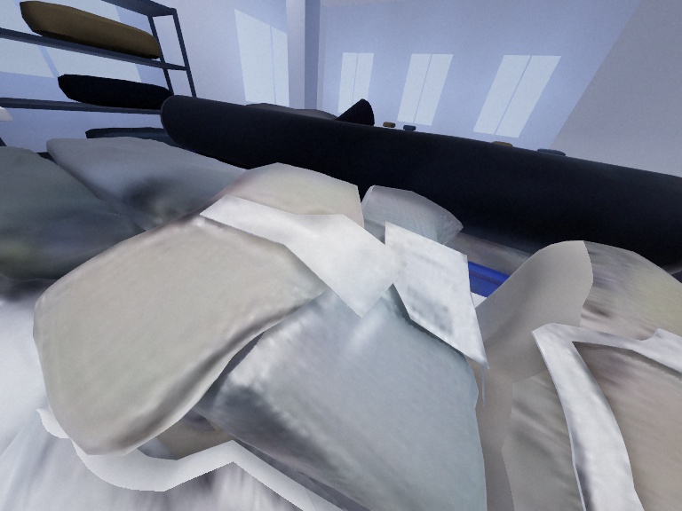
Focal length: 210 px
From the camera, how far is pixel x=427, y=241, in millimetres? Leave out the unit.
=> 138
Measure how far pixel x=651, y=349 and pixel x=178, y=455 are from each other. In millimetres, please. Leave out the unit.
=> 248
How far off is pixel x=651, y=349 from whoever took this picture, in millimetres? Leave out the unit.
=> 90
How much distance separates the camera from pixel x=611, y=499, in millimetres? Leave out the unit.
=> 70
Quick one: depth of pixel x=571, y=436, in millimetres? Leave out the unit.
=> 78
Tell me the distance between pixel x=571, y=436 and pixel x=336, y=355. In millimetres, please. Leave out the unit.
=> 94
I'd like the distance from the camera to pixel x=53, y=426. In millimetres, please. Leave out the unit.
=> 106
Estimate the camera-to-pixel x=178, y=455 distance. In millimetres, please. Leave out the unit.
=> 122
